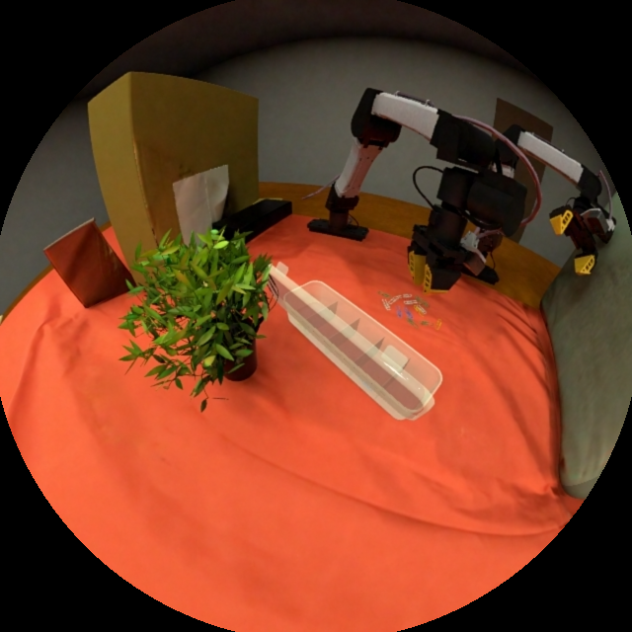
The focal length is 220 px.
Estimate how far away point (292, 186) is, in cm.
123.3
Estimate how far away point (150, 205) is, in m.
0.338
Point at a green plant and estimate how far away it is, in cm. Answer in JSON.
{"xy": [217, 341], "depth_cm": 18.4}
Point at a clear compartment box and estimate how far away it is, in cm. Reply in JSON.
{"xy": [347, 327], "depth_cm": 22.2}
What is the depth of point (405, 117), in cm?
24.3
